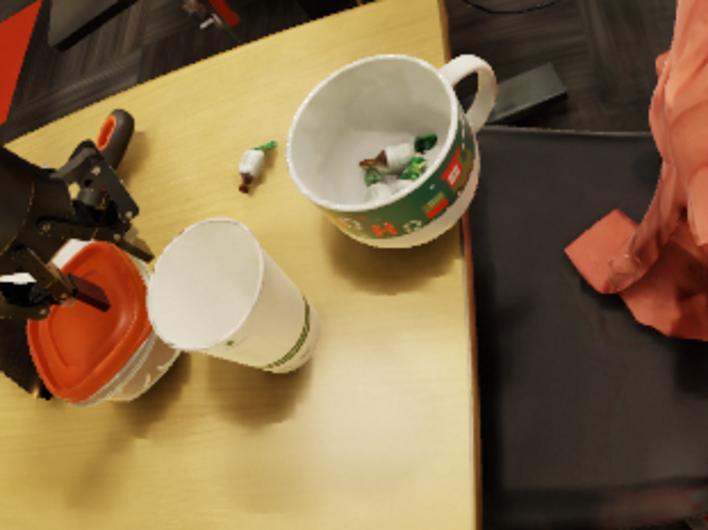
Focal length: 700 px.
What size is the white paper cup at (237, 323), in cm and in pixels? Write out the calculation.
Actual span ≈ 12.1 cm
Edges: (170, 243), (279, 372)
Apparent span = sqrt((279 - 170)^2 + (372 - 243)^2) = 169 px
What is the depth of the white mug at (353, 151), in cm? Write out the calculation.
Actual span ≈ 12.7 cm
Edges: (285, 151), (477, 151)
Apparent span = 477 - 285 = 192 px
Distance = focal length * actual span / apparent span = 700 * 12.7 / 192 = 46.3 cm
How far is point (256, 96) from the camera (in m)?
0.614
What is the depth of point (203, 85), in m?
0.655
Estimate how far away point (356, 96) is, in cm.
47.7
